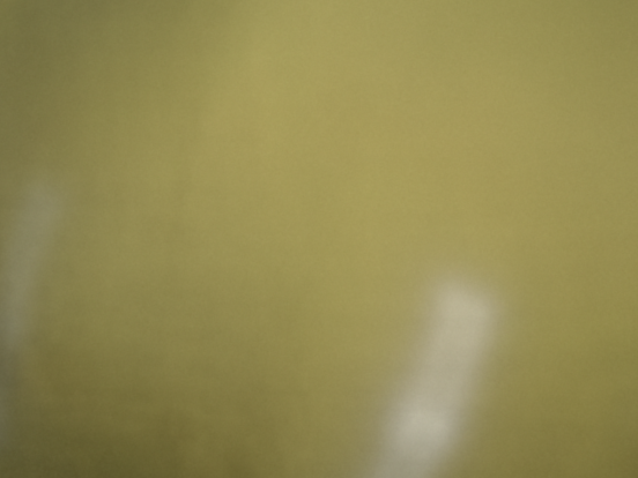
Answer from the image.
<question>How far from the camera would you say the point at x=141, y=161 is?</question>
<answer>74 millimeters</answer>
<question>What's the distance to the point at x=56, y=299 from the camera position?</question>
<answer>75 millimeters</answer>
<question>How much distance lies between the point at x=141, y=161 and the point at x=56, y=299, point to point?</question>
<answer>11 millimeters</answer>
